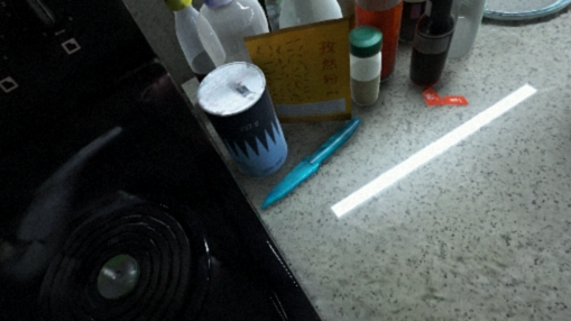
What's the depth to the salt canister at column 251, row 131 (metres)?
0.404
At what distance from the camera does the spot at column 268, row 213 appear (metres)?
0.455
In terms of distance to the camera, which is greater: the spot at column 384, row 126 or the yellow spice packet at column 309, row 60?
spot at column 384, row 126
